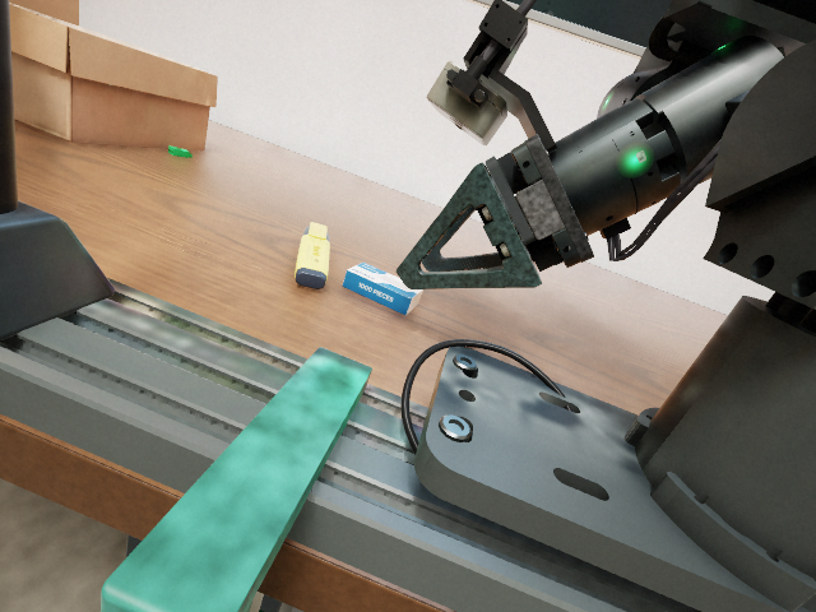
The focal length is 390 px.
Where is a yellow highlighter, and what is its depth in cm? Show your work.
Location: (306, 265)
Endpoints: (297, 259), (328, 265)
Size in the image = √((328 − 297)² + (265 − 259)²) = 32 px
Real size ≈ 2.2 cm
Depth = focal length × real size / size in the image = 390 × 2.2 / 32 = 26.8 cm
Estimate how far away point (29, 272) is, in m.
0.12
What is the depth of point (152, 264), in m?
0.23
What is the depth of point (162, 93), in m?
0.46
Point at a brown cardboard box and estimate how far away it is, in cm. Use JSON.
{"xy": [168, 106], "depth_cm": 47.9}
